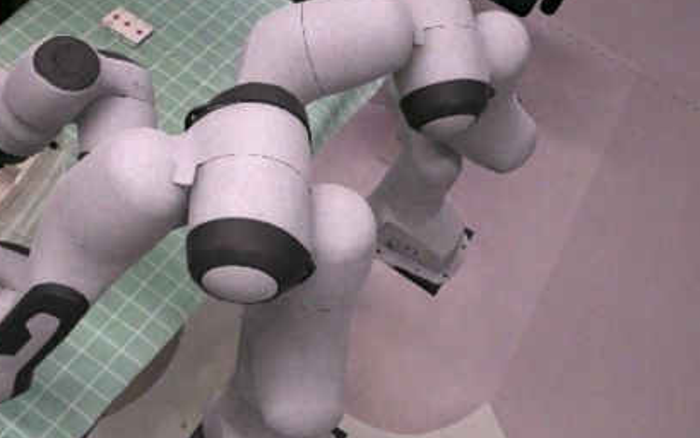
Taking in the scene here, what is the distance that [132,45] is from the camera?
5.536ft

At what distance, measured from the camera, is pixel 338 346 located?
0.970 meters

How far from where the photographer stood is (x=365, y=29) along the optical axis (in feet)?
3.070

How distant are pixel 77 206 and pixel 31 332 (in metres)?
0.168

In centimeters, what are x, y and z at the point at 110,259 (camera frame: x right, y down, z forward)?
(-23.0, 3.8, 80.9)

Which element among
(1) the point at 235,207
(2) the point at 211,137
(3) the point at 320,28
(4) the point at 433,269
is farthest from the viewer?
(4) the point at 433,269

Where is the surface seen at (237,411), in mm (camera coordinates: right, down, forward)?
(-157, 269, 1181)

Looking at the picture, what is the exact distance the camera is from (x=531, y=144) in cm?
132.7

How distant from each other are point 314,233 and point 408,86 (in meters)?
0.291

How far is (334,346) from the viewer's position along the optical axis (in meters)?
0.964

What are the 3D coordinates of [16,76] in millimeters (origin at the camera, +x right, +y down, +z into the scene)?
(-372, -159, 942)

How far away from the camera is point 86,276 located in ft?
2.707

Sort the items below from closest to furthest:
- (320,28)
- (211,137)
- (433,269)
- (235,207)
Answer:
(235,207) → (211,137) → (320,28) → (433,269)

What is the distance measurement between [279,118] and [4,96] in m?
0.392

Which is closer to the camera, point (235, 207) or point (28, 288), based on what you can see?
point (235, 207)

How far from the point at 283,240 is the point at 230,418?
56.5 centimetres

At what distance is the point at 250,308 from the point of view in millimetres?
1064

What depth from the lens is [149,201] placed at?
75.1cm

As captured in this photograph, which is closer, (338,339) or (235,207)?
(235,207)

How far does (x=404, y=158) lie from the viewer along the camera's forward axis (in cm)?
143.5

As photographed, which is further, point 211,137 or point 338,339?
point 338,339

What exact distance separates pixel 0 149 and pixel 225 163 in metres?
0.440

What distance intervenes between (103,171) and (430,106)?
1.326 feet
